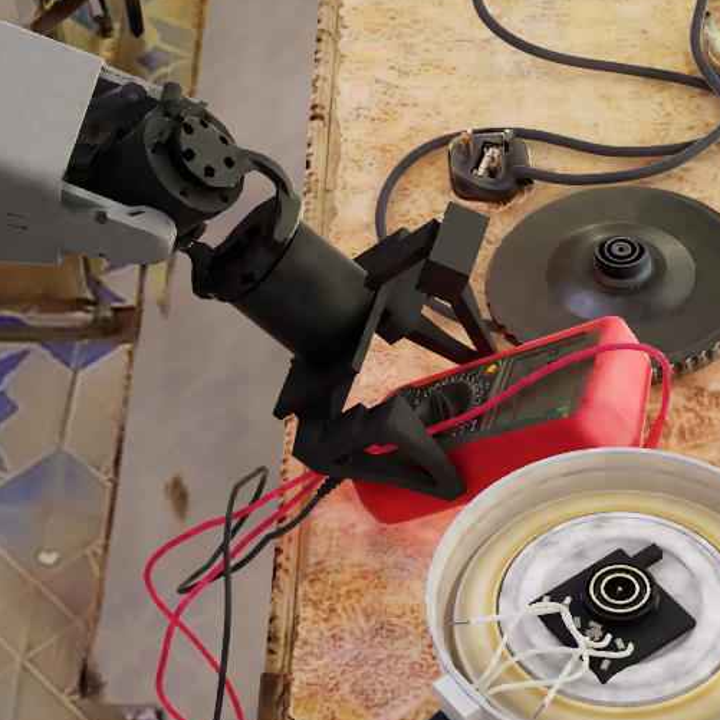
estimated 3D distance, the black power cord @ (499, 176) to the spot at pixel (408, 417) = 30 centimetres
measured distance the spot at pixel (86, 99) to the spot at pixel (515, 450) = 28 centimetres
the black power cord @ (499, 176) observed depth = 158 centimetres
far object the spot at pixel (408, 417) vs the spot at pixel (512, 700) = The spot at pixel (408, 417)
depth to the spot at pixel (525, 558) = 114 centimetres
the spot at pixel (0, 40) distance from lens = 131 centimetres
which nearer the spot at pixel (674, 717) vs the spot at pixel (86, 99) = The spot at pixel (674, 717)
